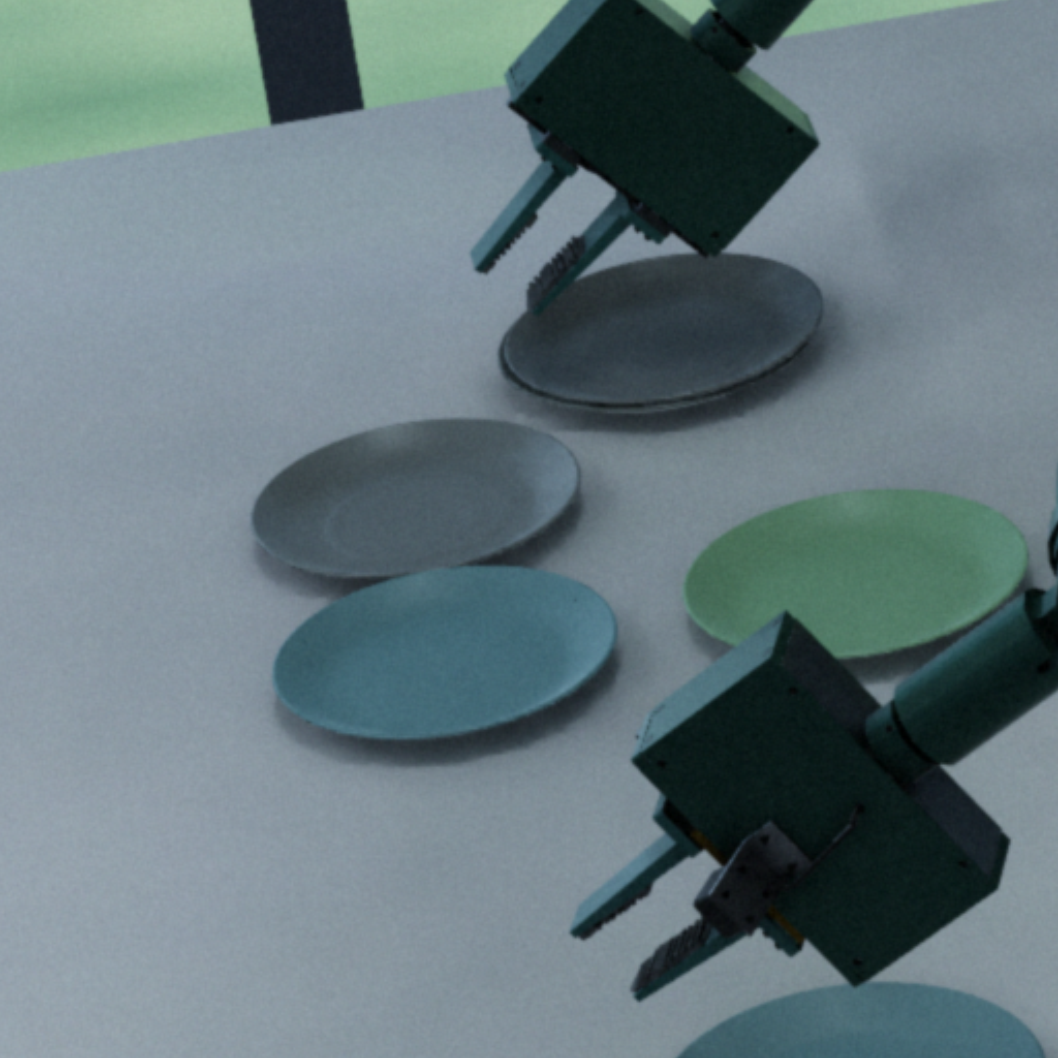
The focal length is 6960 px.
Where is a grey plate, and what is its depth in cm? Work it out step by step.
Pixel: (383, 513)
Edges: (250, 526), (580, 468)
Apparent span = √((580 − 250)² + (526 − 468)²) = 335 px
Actual span ≈ 18.3 cm
Depth = focal length × actual span ÷ apparent span = 6960 × 18.3 ÷ 335 = 380.2 cm
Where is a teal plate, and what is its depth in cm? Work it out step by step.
Pixel: (385, 643)
Edges: (273, 686), (615, 618)
Apparent span = √((615 − 273)² + (686 − 618)²) = 349 px
Actual span ≈ 18.3 cm
Depth = focal length × actual span ÷ apparent span = 6960 × 18.3 ÷ 349 = 365.0 cm
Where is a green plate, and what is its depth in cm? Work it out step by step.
Pixel: (879, 561)
Edges: (682, 595), (1028, 552)
Apparent span = √((1028 − 682)² + (595 − 552)²) = 349 px
Actual span ≈ 18.3 cm
Depth = focal length × actual span ÷ apparent span = 6960 × 18.3 ÷ 349 = 365.0 cm
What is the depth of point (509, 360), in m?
3.93
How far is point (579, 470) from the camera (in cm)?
380.7
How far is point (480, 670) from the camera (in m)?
3.65
